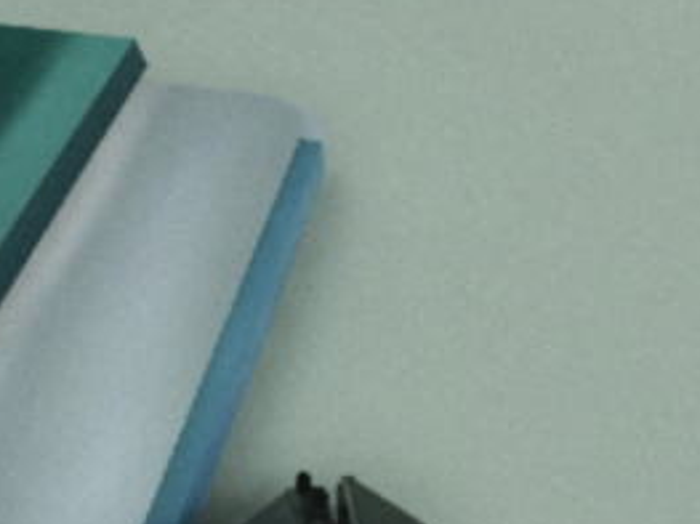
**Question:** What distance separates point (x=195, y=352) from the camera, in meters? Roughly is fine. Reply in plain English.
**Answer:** The estimated depth of point (x=195, y=352) from the camera is 0.10 m.

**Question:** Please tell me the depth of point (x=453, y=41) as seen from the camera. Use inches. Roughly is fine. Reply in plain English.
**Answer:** The range from the camera to point (x=453, y=41) is 6 in.

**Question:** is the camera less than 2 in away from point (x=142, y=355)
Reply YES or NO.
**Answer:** NO

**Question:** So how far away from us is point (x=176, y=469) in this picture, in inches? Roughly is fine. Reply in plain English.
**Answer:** The distance from the camera to point (x=176, y=469) is 3 in.

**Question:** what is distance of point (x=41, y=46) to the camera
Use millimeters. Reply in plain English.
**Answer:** From the lens, point (x=41, y=46) is about 130 mm away.

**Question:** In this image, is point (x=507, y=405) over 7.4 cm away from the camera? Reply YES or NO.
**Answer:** YES

